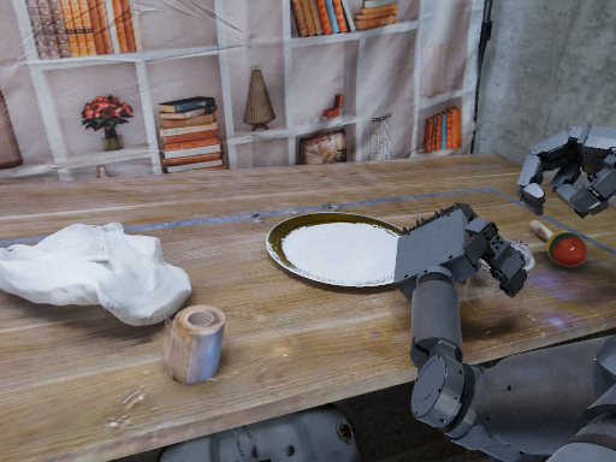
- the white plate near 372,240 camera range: 0.872 meters.
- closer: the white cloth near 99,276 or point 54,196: The white cloth near 99,276.
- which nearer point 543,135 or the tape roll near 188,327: The tape roll near 188,327.
